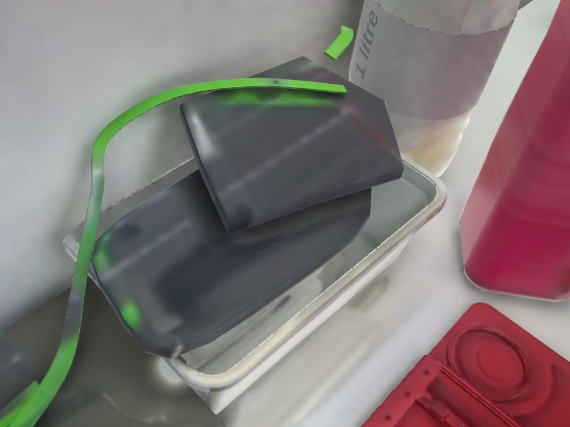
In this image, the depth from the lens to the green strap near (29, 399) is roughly 227 millimeters.
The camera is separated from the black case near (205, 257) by 244 millimeters.
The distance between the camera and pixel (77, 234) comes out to 269 millimeters.
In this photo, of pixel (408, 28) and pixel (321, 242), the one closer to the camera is pixel (321, 242).
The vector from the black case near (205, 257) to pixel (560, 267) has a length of 193 millimeters.
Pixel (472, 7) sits 290 millimeters from the camera.
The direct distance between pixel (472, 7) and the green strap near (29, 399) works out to 266 millimeters.
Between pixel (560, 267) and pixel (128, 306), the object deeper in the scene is pixel (560, 267).
